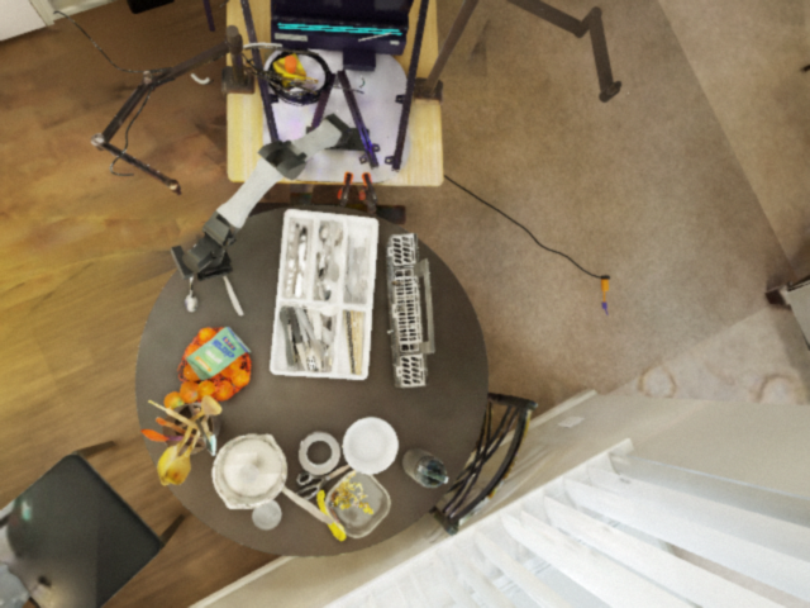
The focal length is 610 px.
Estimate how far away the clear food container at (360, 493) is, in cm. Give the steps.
Actual size ≈ 16.6 cm
Edges: (336, 524), (378, 482)
Size in the image = √((378 − 336)² + (524 − 482)²) = 59 px
Depth = focal length × actual size / size in the image = 610 × 16.6 / 59 = 171.6 cm
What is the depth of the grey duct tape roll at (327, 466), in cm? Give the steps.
Actual size ≈ 12.0 cm
Edges: (303, 468), (333, 438)
Size in the image = √((333 − 303)² + (468 − 438)²) = 42 px
Depth = focal length × actual size / size in the image = 610 × 12.0 / 42 = 174.3 cm
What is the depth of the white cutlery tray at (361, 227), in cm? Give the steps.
Actual size ≈ 29.0 cm
Edges: (277, 291), (373, 299)
Size in the image = √((373 − 277)² + (299 − 291)²) = 96 px
Depth = focal length × actual size / size in the image = 610 × 29.0 / 96 = 184.3 cm
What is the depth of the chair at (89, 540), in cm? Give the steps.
Actual size ≈ 43.9 cm
Edges: (34, 481), (128, 582)
Size in the image = √((128 − 34)² + (582 − 481)²) = 138 px
Depth = focal length × actual size / size in the image = 610 × 43.9 / 138 = 194.1 cm
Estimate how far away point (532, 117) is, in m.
2.885
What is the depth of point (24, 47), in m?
2.515
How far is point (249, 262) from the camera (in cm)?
185.1
